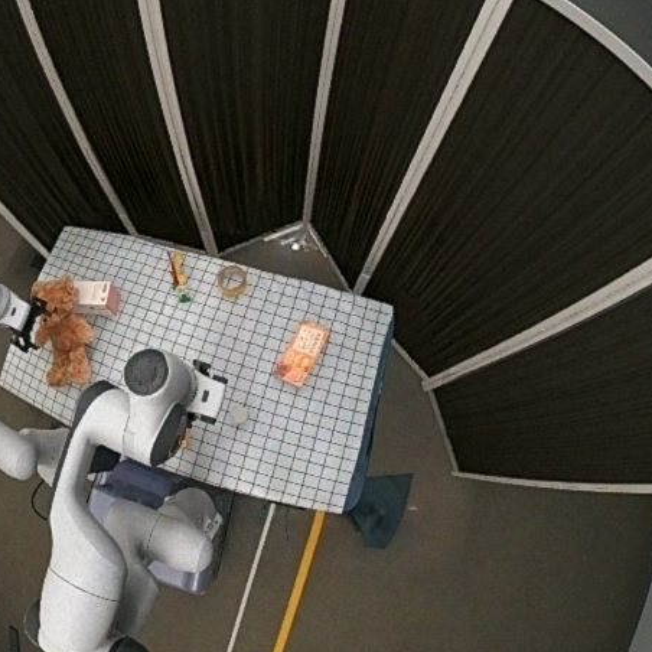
farthest of the dark teal sheet at pixel (377, 528) and the teddy bear at pixel (59, 300): dark teal sheet
direct distance the teddy bear at pixel (59, 300)–the dark teal sheet at pixel (377, 528) (m): 1.714
the folding screen at pixel (155, 94) ↔ the spot at pixel (276, 345) distance (m): 0.931
more remote of the spot at pixel (371, 286) and the folding screen at pixel (155, 94): spot at pixel (371, 286)
